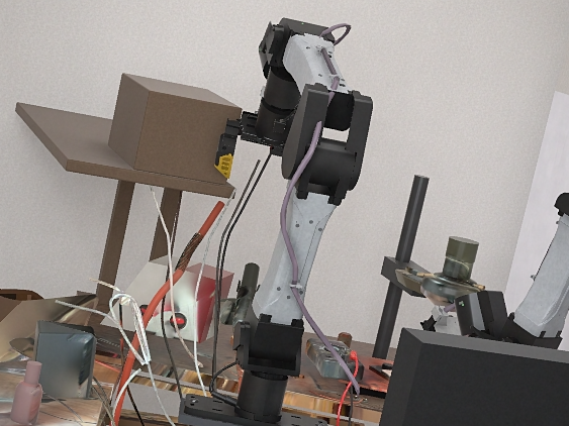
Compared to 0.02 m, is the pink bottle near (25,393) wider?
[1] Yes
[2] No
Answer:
[1]
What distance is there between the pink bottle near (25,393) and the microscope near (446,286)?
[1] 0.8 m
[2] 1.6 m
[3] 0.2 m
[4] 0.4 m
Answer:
[1]
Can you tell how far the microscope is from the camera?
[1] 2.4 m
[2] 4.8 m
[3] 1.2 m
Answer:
[1]
